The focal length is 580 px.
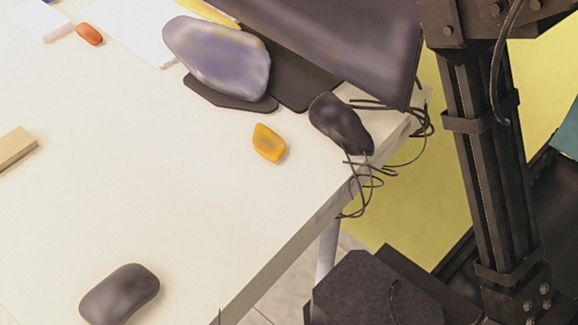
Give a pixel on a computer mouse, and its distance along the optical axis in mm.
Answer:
[119, 284], 643 mm

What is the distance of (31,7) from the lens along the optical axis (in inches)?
39.86

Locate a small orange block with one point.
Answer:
(93, 38)

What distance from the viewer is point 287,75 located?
92.0 cm

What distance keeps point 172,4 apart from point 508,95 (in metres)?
0.803

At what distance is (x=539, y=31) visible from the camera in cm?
25.1

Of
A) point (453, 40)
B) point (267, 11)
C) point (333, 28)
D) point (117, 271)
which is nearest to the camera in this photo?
point (453, 40)

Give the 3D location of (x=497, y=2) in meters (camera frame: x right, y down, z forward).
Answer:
(0.090, -0.069, 0.251)

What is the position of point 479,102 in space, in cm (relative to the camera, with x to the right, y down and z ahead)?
(11.0, -3.5, 33.6)

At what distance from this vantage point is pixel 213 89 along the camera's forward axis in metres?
0.894

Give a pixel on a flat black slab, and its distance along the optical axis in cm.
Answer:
[260,106], 87.2 cm

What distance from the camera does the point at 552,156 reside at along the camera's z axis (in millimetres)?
778

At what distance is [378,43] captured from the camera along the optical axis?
0.750m

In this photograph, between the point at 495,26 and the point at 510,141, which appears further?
the point at 510,141

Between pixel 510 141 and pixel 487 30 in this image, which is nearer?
pixel 487 30

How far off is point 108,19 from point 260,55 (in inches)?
11.45

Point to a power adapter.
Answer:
(340, 123)

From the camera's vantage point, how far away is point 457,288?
0.667 m

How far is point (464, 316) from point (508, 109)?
31.8 cm

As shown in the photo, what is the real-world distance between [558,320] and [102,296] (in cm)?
45.1

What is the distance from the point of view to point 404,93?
0.774 m
